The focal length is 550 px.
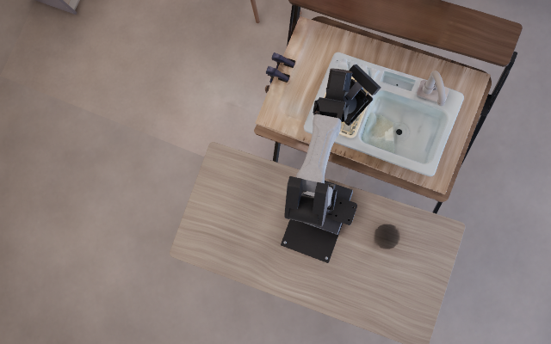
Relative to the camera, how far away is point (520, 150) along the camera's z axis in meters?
2.280

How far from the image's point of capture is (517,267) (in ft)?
7.245

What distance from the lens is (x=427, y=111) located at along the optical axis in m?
1.620

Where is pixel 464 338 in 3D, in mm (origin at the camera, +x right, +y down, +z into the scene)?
(761, 670, 2196)

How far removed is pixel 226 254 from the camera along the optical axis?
1718 millimetres

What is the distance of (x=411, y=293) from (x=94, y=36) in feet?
6.442

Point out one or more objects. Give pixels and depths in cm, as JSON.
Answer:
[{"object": "blue clamp", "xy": [287, 63], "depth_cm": 172.9}, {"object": "faucet", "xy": [436, 79], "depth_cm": 141.4}]

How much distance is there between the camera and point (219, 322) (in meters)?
2.358

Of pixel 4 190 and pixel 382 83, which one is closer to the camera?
pixel 382 83

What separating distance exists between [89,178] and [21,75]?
0.657m

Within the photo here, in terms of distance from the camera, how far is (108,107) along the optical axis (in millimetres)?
2606

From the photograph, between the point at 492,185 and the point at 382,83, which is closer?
the point at 382,83

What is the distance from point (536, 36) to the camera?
2346 millimetres

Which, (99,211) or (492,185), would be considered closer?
(492,185)

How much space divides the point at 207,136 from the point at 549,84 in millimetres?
1500

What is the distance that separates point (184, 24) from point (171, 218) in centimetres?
93.2

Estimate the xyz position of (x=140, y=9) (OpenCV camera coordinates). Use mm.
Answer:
(-658, -792, 2664)

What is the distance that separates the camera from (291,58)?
1762 mm
